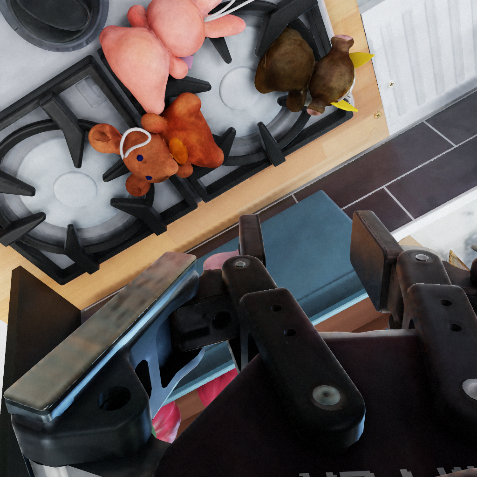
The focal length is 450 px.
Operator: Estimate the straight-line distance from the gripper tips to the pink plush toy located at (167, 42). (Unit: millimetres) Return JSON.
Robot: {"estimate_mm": 148}
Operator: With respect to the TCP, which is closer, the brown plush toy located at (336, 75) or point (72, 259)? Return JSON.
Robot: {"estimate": "brown plush toy located at (336, 75)"}
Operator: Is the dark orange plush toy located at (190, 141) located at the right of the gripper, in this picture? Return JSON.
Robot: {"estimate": false}
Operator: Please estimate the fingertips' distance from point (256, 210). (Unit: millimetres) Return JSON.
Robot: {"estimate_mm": 248}
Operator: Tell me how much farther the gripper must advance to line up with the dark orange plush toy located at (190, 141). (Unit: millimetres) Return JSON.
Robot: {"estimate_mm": 130}
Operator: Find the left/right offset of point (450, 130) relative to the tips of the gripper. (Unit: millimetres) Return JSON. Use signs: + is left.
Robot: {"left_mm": -159}
